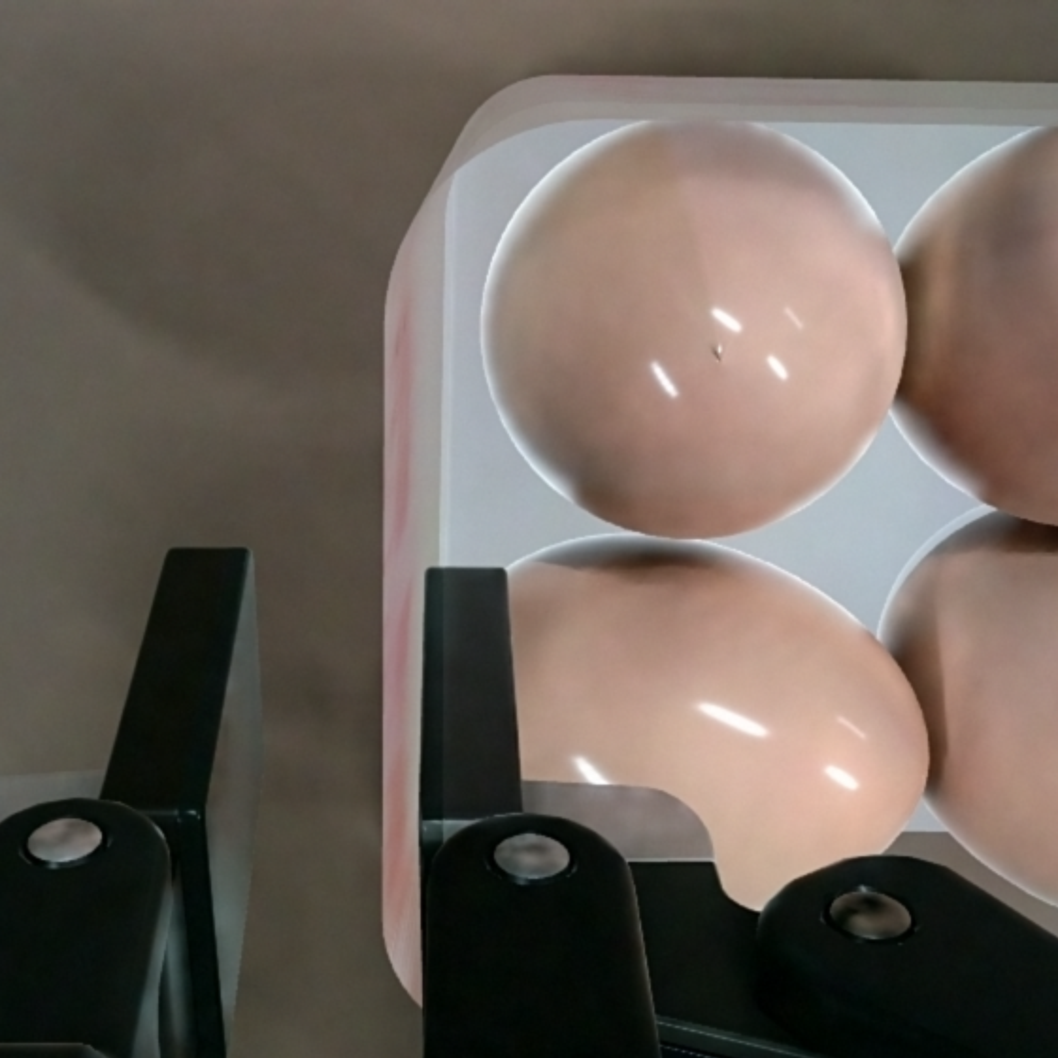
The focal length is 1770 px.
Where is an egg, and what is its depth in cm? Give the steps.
Position in the image: (640, 325)
Edges: (480, 330), (906, 330)
Size in pixels = 906 − 480 = 426 px
Real size ≈ 3.7 cm
Depth = focal length × real size / size in pixels = 1770 × 3.7 / 426 = 15.4 cm
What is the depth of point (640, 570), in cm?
17.6
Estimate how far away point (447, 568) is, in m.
0.14
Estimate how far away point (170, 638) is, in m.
0.13
